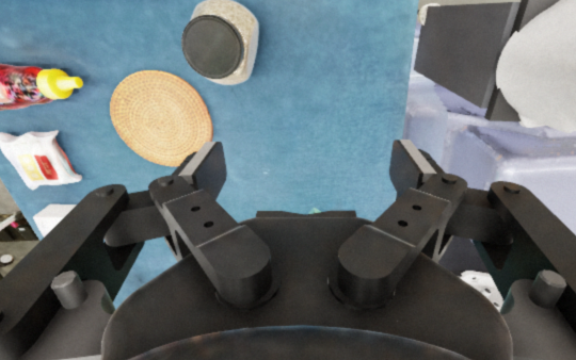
the point at (315, 258) to the round woven coaster at (161, 110) straight line (cm): 45
the round woven coaster at (161, 110)-the point at (116, 248) closer to camera: point at (116, 248)
depth reading for the point at (246, 239) (cm): 7
camera depth of the point at (116, 240) (cm): 11
camera depth of the point at (308, 60) (cm): 40
sensor-to-point at (128, 129) distance (cm): 47
